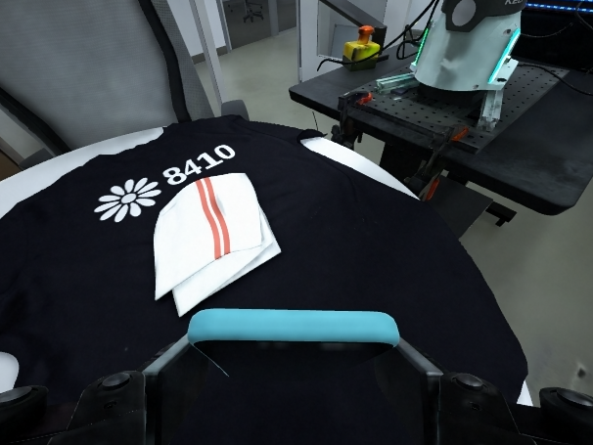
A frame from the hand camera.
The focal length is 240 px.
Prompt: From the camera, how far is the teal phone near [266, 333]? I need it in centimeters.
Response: 7.0 centimetres.

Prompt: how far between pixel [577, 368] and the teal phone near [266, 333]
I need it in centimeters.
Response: 136.2 centimetres.

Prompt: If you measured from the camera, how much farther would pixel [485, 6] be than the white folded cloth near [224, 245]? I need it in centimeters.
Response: 4.9 centimetres.

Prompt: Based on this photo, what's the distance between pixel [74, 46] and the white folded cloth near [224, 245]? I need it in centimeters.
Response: 49.2 centimetres.

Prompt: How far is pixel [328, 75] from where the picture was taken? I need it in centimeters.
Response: 67.1 centimetres.

